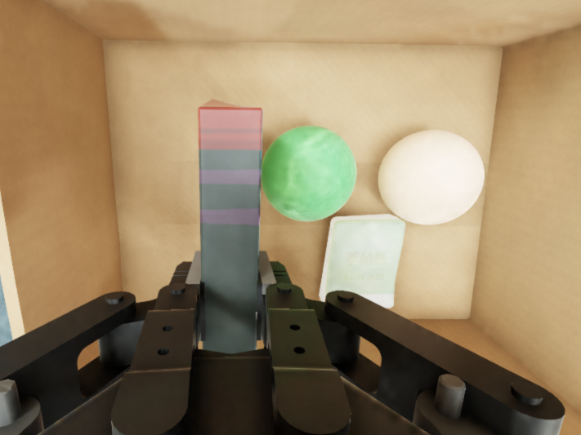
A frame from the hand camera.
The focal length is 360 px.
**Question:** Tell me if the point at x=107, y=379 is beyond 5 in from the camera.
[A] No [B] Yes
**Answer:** A

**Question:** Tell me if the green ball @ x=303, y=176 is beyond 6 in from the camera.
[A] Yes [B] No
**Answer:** A

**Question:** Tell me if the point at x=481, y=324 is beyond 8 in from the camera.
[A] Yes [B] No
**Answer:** A

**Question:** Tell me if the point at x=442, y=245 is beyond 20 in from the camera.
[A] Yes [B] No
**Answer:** B

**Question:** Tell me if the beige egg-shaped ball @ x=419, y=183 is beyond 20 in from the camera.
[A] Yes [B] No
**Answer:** B

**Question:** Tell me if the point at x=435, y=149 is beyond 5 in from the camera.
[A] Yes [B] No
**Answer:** A

